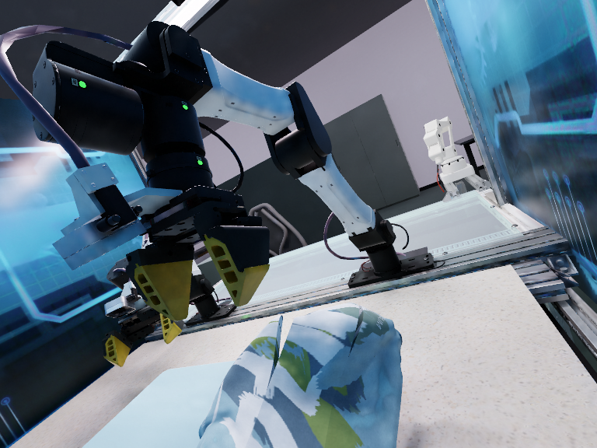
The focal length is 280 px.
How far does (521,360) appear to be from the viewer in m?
0.31

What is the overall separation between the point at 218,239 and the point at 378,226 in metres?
0.46

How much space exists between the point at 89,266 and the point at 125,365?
368 mm

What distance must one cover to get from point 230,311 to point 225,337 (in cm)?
16.5

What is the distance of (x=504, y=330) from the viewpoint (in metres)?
0.36

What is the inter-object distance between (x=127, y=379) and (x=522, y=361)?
866mm

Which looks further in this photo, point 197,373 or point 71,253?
point 197,373

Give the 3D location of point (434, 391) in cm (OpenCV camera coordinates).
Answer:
(15.6, 19.2, 32.1)

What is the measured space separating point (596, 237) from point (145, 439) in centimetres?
63.3

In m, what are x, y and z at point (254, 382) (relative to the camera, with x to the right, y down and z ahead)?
(-0.043, 0.155, 0.275)

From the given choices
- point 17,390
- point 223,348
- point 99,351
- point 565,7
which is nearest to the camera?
point 565,7

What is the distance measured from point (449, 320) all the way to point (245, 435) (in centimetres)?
33.3

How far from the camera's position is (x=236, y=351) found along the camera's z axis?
24.72 inches

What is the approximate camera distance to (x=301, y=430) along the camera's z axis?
9.54 inches

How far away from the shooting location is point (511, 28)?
15.90 inches

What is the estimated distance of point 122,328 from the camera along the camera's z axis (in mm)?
624

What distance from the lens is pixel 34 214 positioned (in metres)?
0.89

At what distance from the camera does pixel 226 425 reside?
24.7cm

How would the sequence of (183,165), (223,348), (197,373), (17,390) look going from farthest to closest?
(17,390) → (223,348) → (197,373) → (183,165)

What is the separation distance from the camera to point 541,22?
32.8 cm

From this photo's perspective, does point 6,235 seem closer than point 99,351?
Yes

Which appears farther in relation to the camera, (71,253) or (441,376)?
(441,376)

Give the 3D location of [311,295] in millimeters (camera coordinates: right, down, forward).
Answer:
(34, 190, 752)
